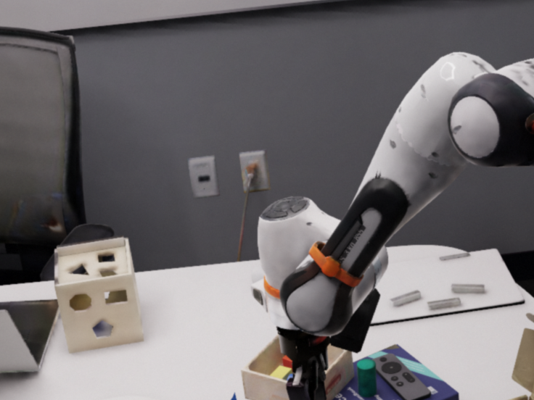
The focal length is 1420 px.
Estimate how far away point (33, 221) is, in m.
3.410
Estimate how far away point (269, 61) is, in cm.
366.6
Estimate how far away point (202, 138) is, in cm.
376.1
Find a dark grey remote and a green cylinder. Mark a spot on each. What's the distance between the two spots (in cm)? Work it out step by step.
Dark grey remote: pixel (403, 380), depth: about 230.7 cm
Green cylinder: pixel (363, 367), depth: about 226.6 cm
Gap across the image: about 7.1 cm
Depth gap = 230.7 - 226.6 = 4.1 cm
Total distance = sqrt(gap across the image^2 + depth gap^2) = sqrt(7.1^2 + 4.1^2) = 8.2 cm
